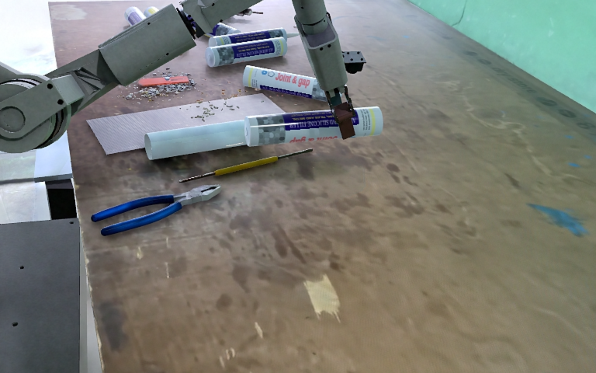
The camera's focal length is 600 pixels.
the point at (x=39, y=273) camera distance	4.6ft
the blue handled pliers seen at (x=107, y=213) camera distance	2.9ft
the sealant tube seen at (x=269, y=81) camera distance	4.4ft
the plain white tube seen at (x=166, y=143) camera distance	3.4ft
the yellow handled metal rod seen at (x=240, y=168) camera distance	3.4ft
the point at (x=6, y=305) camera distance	4.3ft
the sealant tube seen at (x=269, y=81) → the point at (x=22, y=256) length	2.4ft
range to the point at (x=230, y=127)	3.6ft
